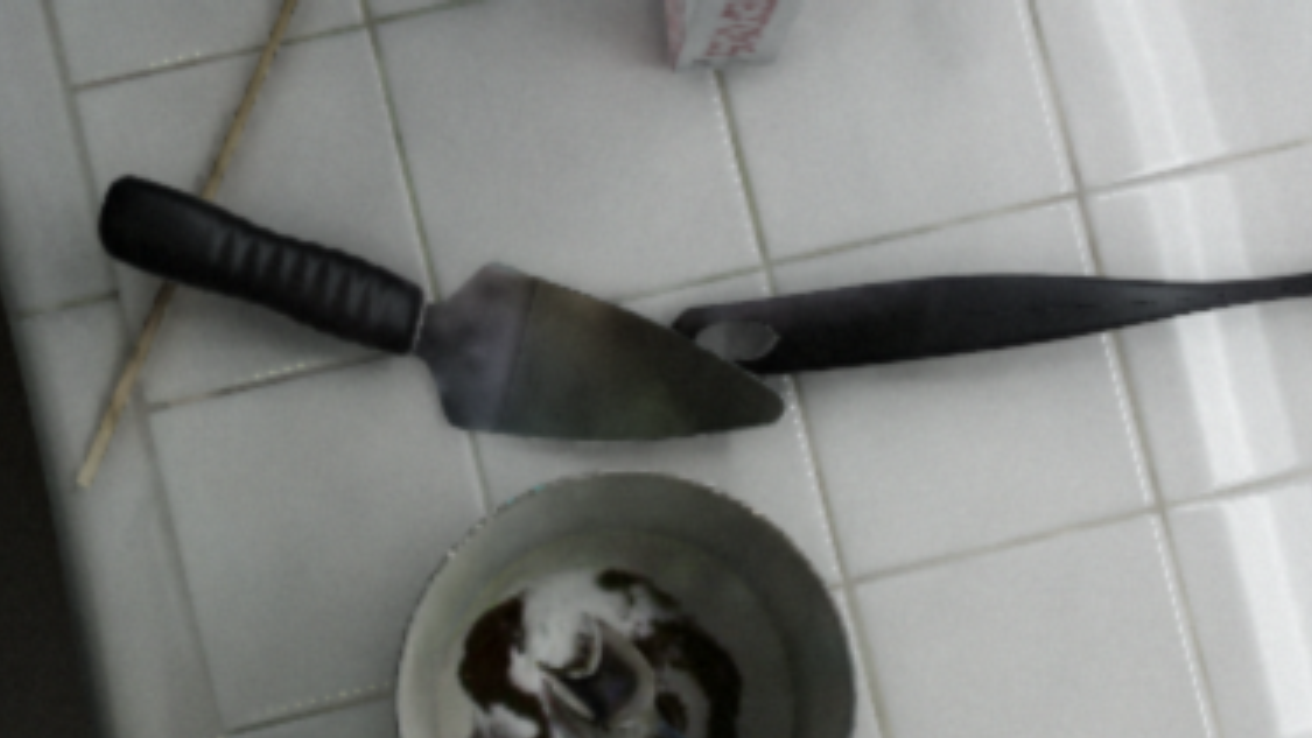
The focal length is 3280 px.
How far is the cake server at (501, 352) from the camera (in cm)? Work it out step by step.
True size ≈ 21.5 cm
Edges: (102, 209), (724, 433)
Size in pixels = √((724 − 102)² + (433 − 209)²) = 661 px
Depth = focal length × true size / size in pixels = 3280 × 21.5 / 661 = 106.7 cm
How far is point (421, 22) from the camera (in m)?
1.11
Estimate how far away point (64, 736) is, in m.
2.00
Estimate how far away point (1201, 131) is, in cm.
112.8
